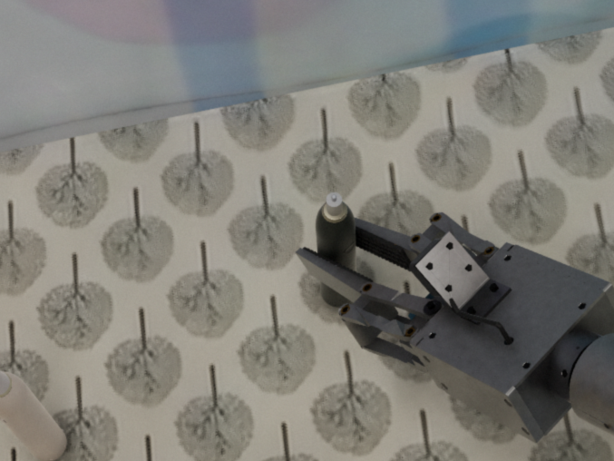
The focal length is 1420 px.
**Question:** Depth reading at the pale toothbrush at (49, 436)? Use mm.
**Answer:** 888 mm

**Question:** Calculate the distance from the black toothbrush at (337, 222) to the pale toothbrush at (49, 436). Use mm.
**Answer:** 229 mm

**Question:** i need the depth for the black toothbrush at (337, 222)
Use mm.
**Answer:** 833 mm

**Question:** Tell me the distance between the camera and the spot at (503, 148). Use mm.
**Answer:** 1002 mm

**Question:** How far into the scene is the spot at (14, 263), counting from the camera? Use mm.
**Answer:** 982 mm

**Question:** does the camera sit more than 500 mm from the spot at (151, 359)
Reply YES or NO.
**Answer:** YES

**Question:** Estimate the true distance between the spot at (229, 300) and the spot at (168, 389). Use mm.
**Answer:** 74 mm

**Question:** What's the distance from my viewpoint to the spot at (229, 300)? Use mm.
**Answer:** 965 mm

